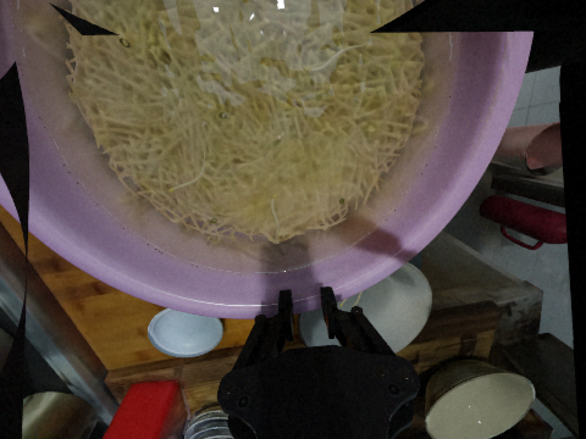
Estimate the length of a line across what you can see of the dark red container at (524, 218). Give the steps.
Actual span: about 19.4 cm
Endpoints: (517, 244), (529, 203)
Span in pixels = sqrt((529 - 517)^2 + (244 - 203)^2) = 43 px
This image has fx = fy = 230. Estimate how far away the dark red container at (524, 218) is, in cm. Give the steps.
Depth = focal length * actual span / span in pixels = 230 * 19.4 / 43 = 103.8 cm
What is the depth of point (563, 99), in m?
0.02
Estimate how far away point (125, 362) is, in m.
0.35
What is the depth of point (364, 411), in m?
0.09
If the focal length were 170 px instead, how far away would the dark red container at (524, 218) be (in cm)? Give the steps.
Depth = focal length * actual span / span in pixels = 170 * 19.4 / 43 = 76.7 cm
